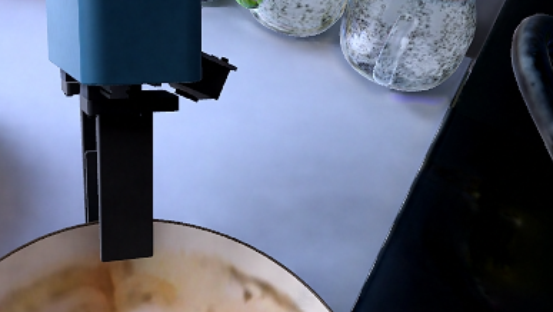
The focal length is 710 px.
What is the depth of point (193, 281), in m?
0.35
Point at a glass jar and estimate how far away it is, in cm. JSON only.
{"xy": [389, 33], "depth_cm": 50.9}
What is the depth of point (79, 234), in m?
0.34
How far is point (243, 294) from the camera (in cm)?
34.7
